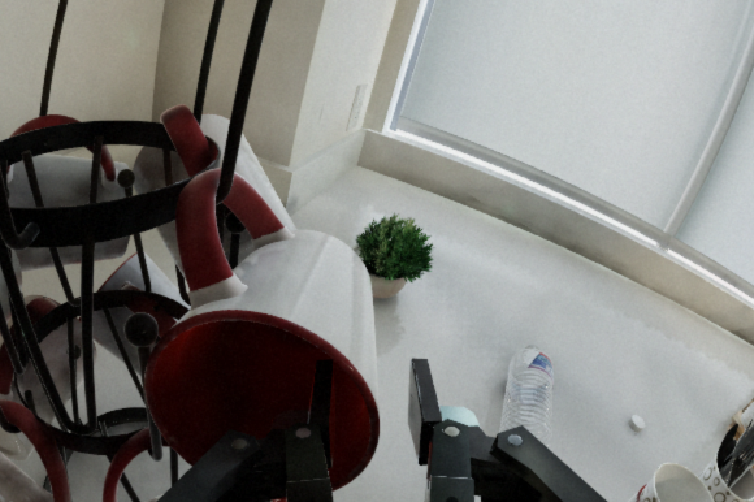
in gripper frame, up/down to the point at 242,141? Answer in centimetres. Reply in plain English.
It's 7.8 cm up.

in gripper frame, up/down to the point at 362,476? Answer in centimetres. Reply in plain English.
It's 24.9 cm down.

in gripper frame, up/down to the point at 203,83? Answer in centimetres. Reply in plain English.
It's 11.6 cm up.

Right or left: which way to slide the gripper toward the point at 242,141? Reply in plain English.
Left!

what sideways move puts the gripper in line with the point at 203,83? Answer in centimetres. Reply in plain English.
It comes to 8.5 cm to the left.

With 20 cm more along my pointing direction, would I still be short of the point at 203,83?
no

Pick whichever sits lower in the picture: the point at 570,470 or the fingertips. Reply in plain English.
The point at 570,470 is lower in the picture.

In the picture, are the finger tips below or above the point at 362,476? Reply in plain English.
In the picture, the finger tips are above the point at 362,476.

